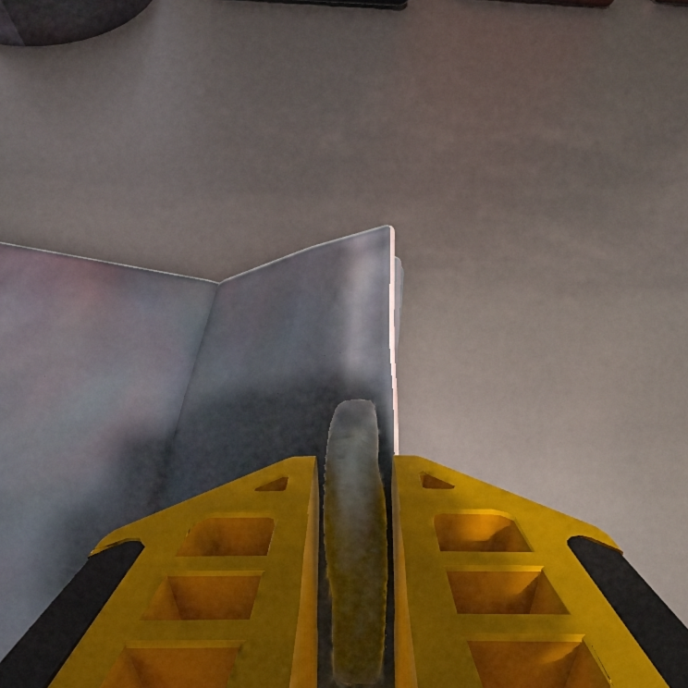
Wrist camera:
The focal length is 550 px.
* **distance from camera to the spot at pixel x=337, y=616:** 3 in
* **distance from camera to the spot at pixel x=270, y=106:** 9 in
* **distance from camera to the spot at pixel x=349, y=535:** 3 in
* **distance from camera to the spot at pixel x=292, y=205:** 8 in
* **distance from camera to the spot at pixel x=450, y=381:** 7 in
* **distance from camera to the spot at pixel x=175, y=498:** 5 in
